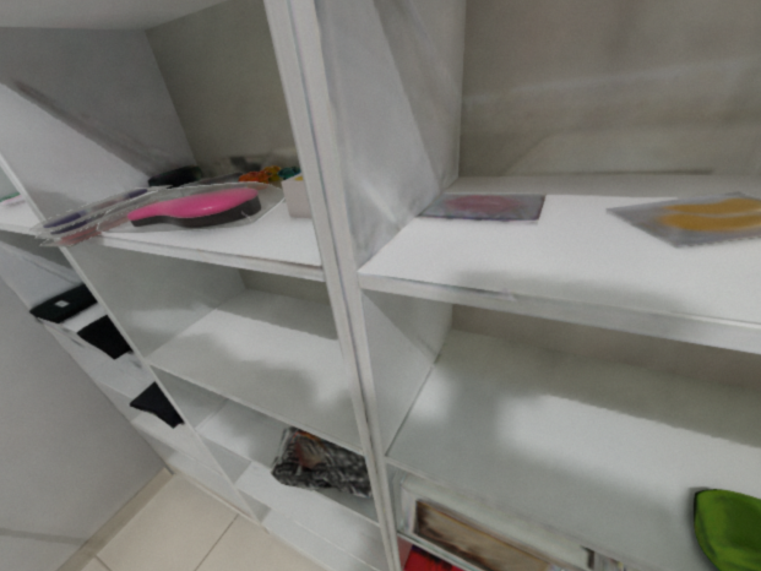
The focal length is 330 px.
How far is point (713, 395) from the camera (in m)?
0.420
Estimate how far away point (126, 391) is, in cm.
92.8
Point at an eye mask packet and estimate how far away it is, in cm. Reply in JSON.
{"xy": [670, 217], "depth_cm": 25.4}
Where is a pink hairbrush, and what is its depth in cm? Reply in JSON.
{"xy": [229, 199], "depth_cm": 36.2}
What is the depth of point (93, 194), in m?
0.526
